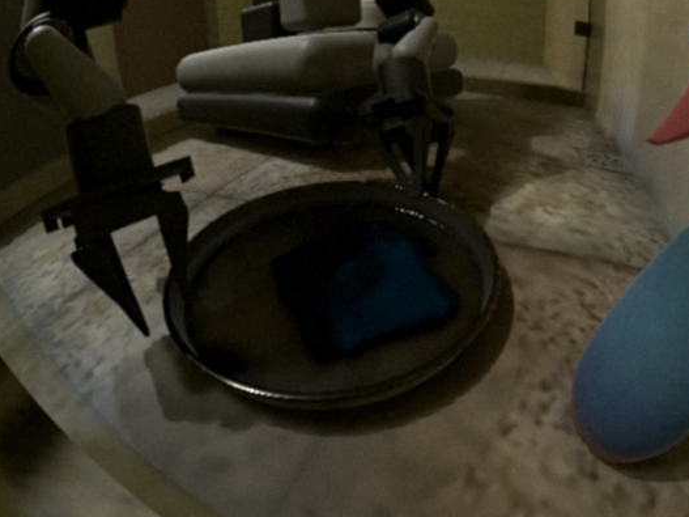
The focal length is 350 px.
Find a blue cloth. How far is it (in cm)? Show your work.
Position in the image: (352, 282)
Endpoints: (291, 307), (427, 263)
Span in the image = √((427 - 291)² + (307 - 263)²) = 143 px
Physical span ≈ 11.4 cm
Distance from the camera = focal length × physical span / span in the image = 350 × 11.4 / 143 = 27.9 cm
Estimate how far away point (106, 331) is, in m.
0.232
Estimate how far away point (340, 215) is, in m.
0.377
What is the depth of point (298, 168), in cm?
50.8
